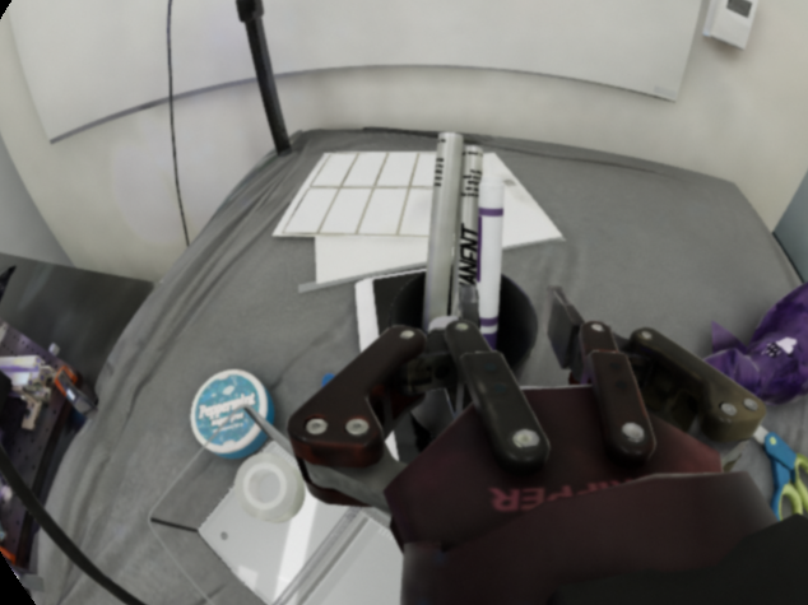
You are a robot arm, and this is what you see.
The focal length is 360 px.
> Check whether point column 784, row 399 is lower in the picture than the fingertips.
Yes.
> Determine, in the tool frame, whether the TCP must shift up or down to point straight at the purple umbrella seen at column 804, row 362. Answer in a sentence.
Move the gripper down.
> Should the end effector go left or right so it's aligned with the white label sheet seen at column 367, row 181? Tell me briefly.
Going by the photo, left.
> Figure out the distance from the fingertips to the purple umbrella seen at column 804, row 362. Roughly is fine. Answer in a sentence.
I'd put it at 13 in.
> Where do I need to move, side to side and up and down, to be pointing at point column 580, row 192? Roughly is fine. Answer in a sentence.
It needs 6 in right and 0 in up.
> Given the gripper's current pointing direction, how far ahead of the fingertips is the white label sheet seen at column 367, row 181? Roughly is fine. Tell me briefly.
14 in in the pointing direction.
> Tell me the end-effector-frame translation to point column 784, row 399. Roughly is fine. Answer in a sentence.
Go 12 in right, 5 in down and 1 in forward.
